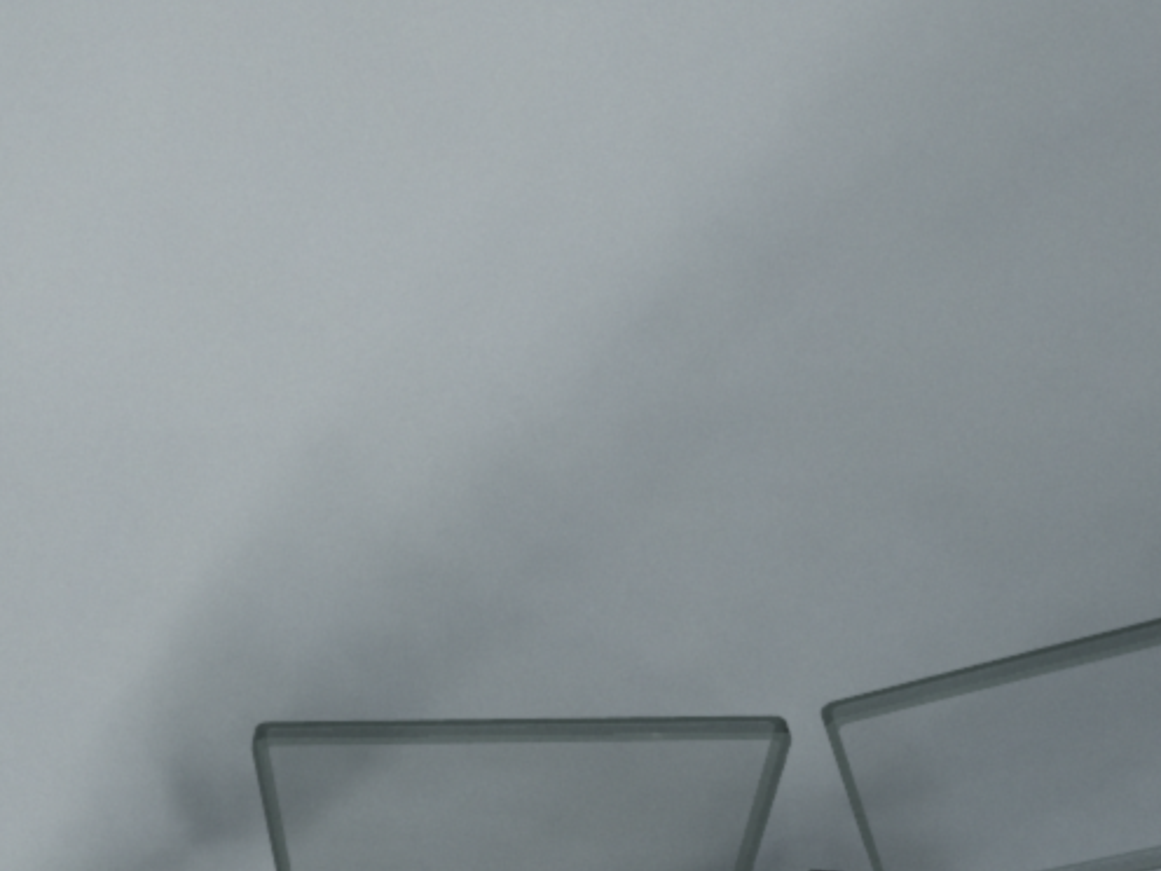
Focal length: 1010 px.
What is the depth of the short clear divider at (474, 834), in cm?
10.4
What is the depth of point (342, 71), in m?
0.060
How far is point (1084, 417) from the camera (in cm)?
7.5
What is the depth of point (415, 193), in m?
0.064
